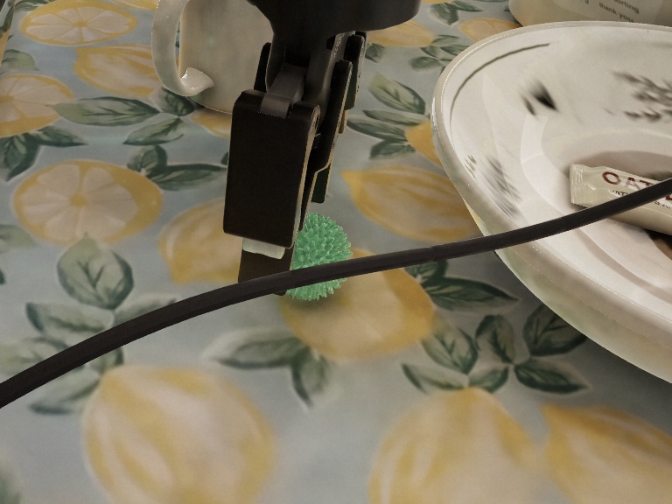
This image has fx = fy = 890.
* **more distant of point (372, 261) / point (250, 432):** point (250, 432)
* **spatial distance point (317, 111) to point (434, 43) (m):** 0.405
* **point (363, 410) z distance from camera (m):** 0.368
* **range to point (317, 111) (m):** 0.304
* **closer one (point (644, 195), point (524, 206)):** point (644, 195)
